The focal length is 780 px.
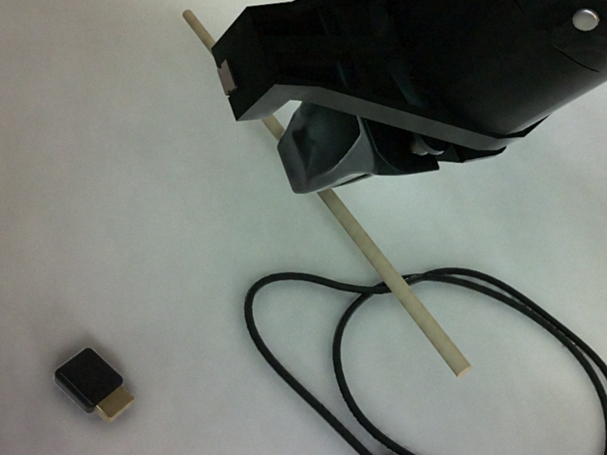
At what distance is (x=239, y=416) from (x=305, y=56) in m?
0.163

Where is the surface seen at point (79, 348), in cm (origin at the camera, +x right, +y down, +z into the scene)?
(-8.4, 4.6, 29.6)

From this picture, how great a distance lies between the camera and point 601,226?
43.4cm

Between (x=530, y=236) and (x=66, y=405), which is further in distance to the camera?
(x=530, y=236)

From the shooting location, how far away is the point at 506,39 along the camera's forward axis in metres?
0.176

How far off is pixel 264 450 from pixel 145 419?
45 millimetres

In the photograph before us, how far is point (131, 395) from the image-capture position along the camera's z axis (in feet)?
0.925

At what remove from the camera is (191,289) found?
12.90 inches

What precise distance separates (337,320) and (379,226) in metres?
0.065

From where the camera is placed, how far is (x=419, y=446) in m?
0.310

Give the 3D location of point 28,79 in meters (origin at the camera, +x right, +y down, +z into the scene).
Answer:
(-0.132, -0.071, 0.379)

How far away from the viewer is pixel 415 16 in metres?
0.191

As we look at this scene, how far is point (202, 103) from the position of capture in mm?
404

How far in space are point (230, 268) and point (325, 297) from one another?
0.144 feet

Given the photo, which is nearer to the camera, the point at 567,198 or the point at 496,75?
the point at 496,75

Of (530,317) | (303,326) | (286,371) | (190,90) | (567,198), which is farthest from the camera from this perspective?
(567,198)

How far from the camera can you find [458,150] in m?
0.229
